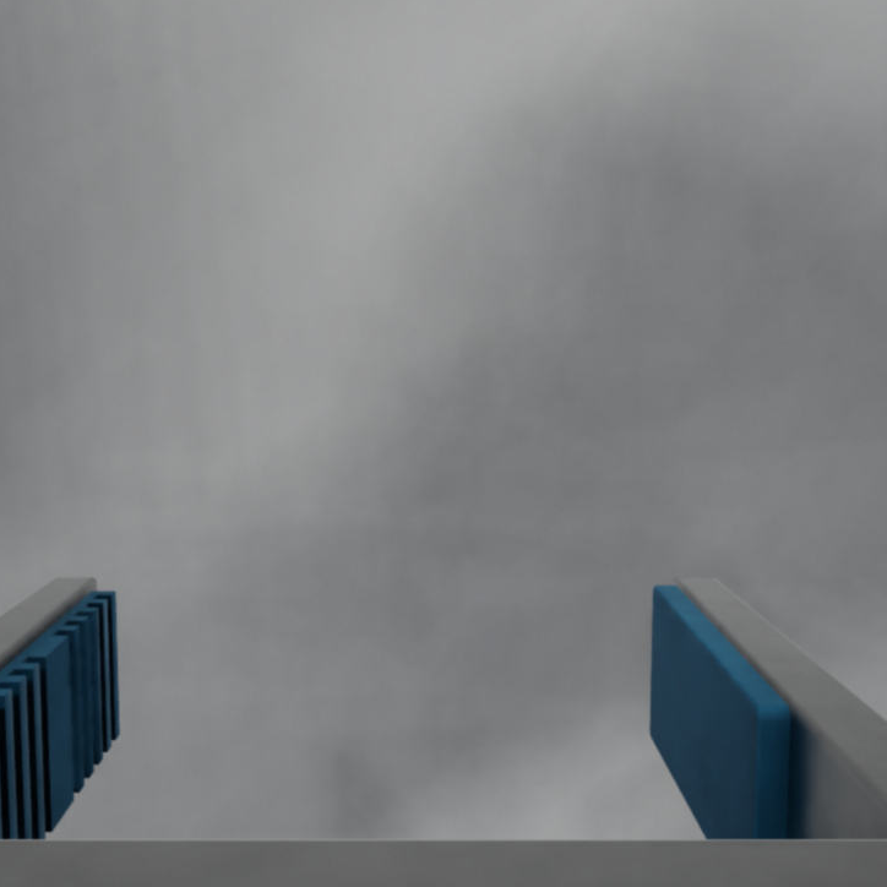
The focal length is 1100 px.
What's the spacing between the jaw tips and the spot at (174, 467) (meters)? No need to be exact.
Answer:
Looks like 0.11 m.
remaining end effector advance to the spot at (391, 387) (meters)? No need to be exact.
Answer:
Around 0.09 m to go.
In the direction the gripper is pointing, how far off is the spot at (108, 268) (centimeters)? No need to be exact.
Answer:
9 cm ahead.
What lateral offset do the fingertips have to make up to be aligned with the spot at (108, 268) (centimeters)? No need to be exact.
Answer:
I'd say 6 cm left.
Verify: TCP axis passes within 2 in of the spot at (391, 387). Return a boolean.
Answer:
true
